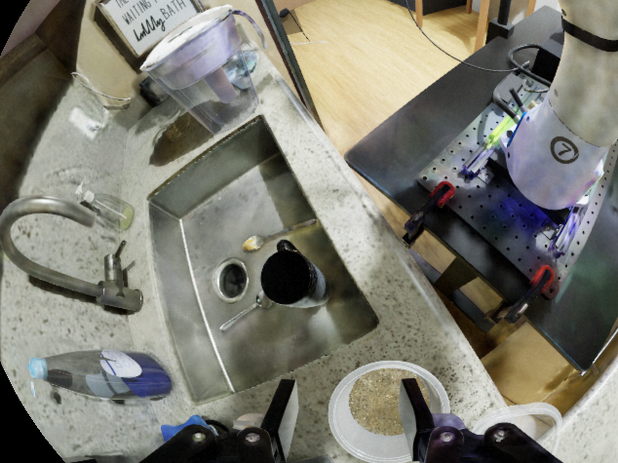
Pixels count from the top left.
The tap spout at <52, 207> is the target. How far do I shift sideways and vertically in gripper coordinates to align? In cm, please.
36.0 centimetres left, 9.3 centimetres up
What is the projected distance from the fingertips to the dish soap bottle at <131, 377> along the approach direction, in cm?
15.2 centimetres
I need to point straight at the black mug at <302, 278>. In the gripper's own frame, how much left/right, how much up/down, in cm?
9.2 centimetres left, 4.7 centimetres down
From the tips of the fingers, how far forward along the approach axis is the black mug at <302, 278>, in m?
0.403 metres
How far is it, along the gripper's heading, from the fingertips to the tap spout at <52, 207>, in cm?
6.2 centimetres
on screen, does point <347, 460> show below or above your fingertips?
below
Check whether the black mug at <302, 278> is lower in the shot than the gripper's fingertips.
no
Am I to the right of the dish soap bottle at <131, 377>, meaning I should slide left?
yes
